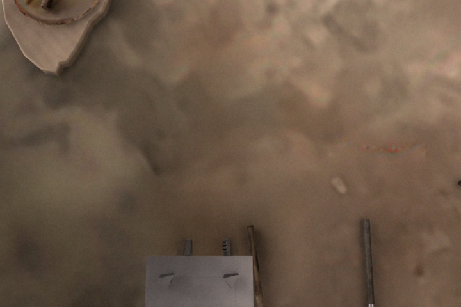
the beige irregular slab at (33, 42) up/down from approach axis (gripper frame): Up 119mm.
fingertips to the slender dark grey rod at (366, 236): 104mm.
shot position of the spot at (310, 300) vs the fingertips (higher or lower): Lower.
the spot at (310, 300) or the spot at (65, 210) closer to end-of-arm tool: The spot at (310, 300).
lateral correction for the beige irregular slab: Left.
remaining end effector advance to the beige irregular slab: 85mm.
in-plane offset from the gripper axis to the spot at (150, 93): Left 43mm; up 83mm.
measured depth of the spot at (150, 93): 264mm.
